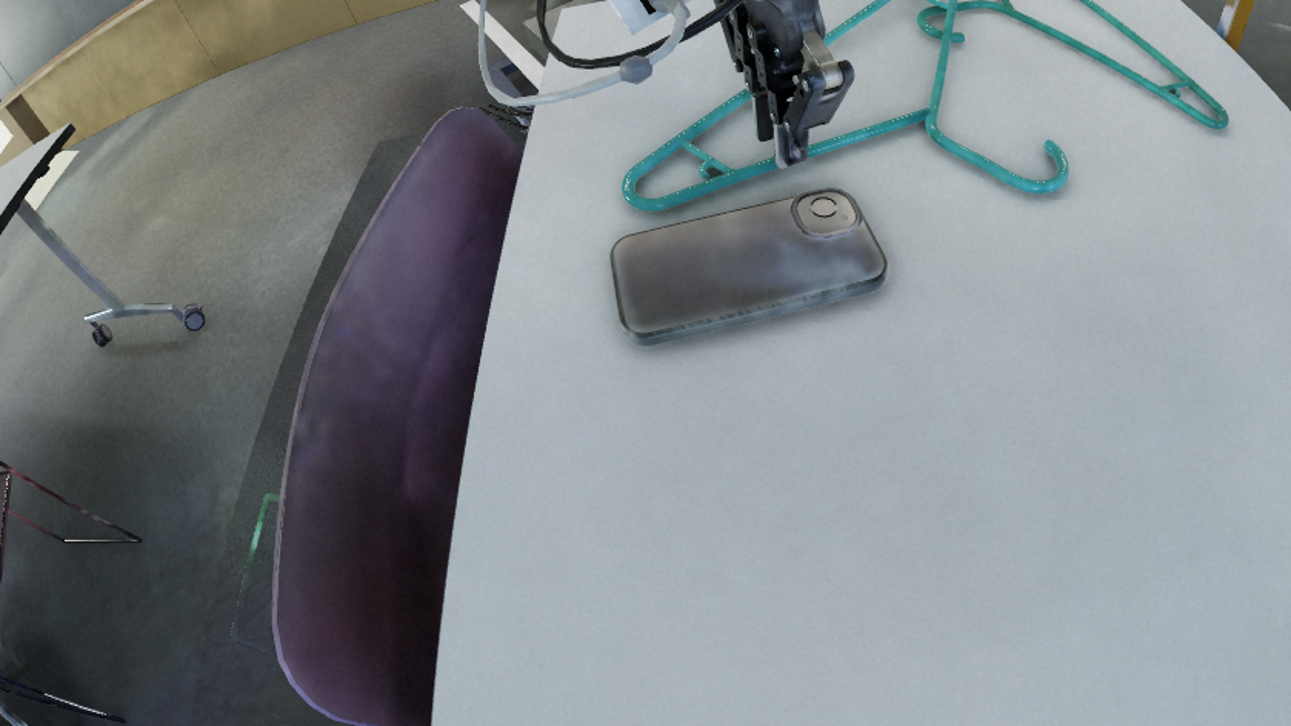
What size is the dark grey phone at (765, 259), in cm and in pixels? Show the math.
Real span ≈ 15.2 cm
Endpoints: (615, 296), (873, 234)
Span in pixels = √((873 − 615)² + (296 − 234)²) = 265 px
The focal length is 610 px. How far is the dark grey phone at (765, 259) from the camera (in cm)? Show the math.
Distance from the camera = focal length × real span ÷ span in pixels = 610 × 15.2 ÷ 265 = 35.0 cm
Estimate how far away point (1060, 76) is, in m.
0.415
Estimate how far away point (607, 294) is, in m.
0.358
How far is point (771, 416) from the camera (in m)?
0.292
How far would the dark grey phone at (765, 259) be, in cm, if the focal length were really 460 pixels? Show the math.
Distance from the camera = focal length × real span ÷ span in pixels = 460 × 15.2 ÷ 265 = 26.4 cm
